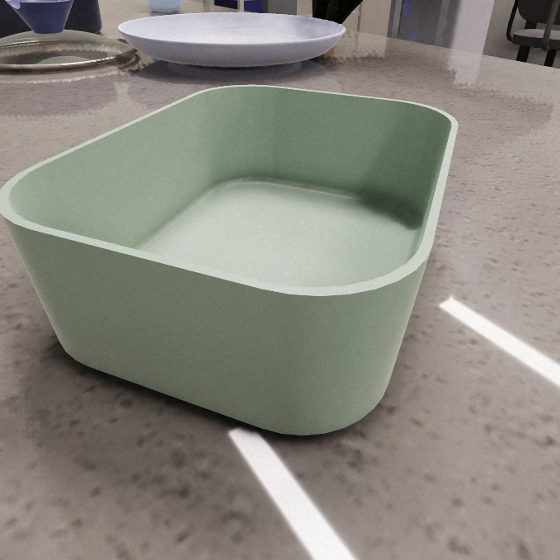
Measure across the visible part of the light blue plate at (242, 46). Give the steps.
Physical size ≈ 19.1 cm
Opposite edges: (126, 41), (338, 41)
Size in the image = 338 - 126 = 212 px
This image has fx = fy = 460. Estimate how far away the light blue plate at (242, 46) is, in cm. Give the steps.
Depth = focal length × physical size / size in the image = 460 × 19.1 / 212 = 41.4 cm
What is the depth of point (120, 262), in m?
0.09
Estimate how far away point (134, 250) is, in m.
0.09
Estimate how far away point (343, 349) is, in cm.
8.5
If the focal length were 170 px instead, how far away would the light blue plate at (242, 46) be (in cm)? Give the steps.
Depth = focal length × physical size / size in the image = 170 × 19.1 / 212 = 15.3 cm
